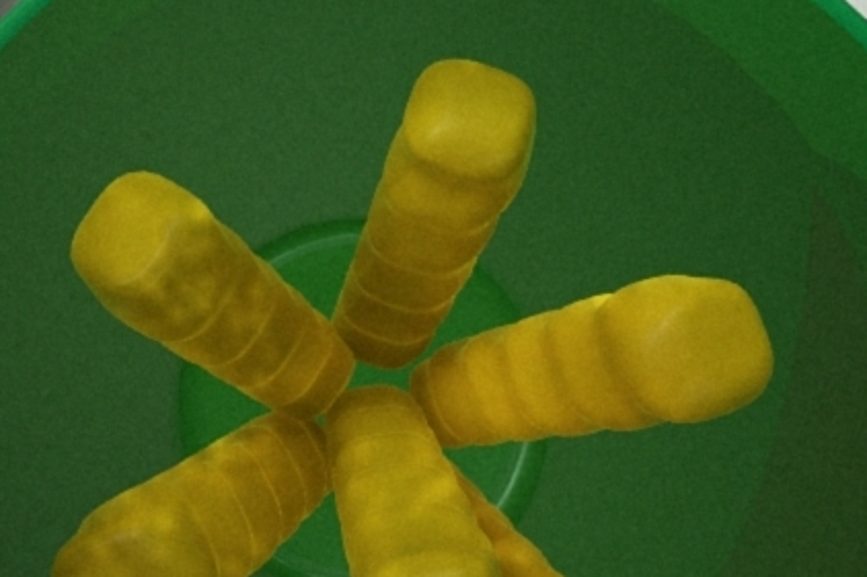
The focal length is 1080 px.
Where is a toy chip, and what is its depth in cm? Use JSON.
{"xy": [701, 358], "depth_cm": 9.1}
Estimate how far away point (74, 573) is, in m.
0.089
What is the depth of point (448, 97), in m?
0.097
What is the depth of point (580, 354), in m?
0.102
